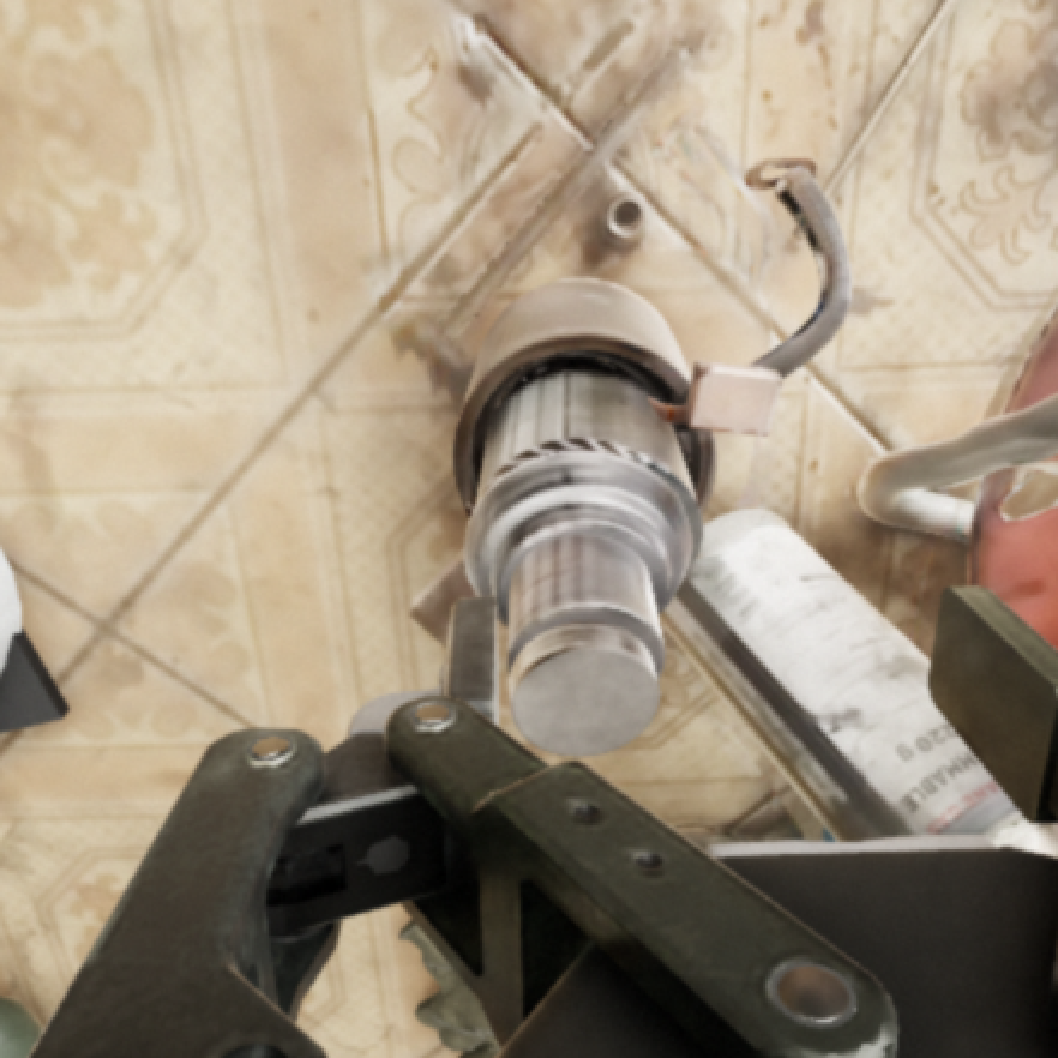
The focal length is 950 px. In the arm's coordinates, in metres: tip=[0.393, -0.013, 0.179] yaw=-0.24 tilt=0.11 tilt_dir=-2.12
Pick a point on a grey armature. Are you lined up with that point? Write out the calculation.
Grey armature: pixel (569, 567)
Where the gripper would land: (656, 453)
Gap right in the image: about -0.024 m
Gap up in the image: about -0.007 m
Image right, in the arm's axes = (cos(yaw), sin(yaw)) = (cos(-0.24), sin(-0.24)) = (0.971, -0.238)
Image up, in the arm's axes = (-sin(yaw), cos(yaw)) = (0.238, 0.971)
Move = gap right * image right + gap up * image up = -0.024 * (0.971, -0.238) + (-0.007) * (0.238, 0.971) = (-0.025, -0.001) m
Target = tip + move = (0.393, -0.013) + (-0.025, -0.001) = (0.368, -0.014) m
Length of the move = sqrt((-0.025)^2 + (-0.001)^2) = 0.025 m
Lined up (within 0.02 m)? 0.025 >= 0.02, so no
